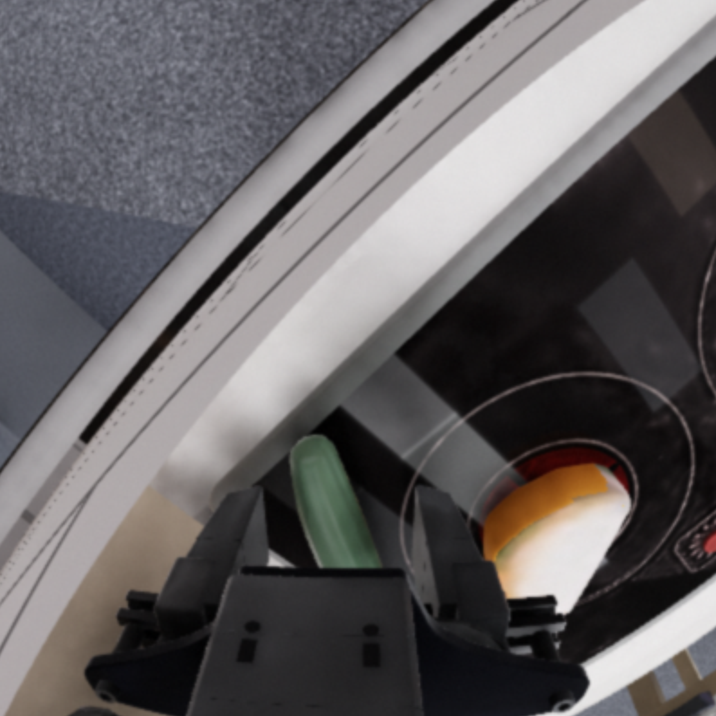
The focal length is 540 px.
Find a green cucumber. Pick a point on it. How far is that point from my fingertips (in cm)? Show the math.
Where the fingertips would meet: at (339, 526), depth ≈ 15.2 cm
Green cucumber: at (320, 480), depth ≈ 14.3 cm
Forward = object depth - fingertip depth = 14.3 - 15.2 = -0.9 cm
Right of the fingertips ≈ -0.5 cm
Down from the fingertips ≈ -1.5 cm
Straight-line distance = √(forward² + right² + down²) = √((-0.9)² + (-0.5)² + (-1.5)²) = 1.8 cm
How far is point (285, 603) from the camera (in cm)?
7.1
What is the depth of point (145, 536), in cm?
15.4
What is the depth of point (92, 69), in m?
0.563
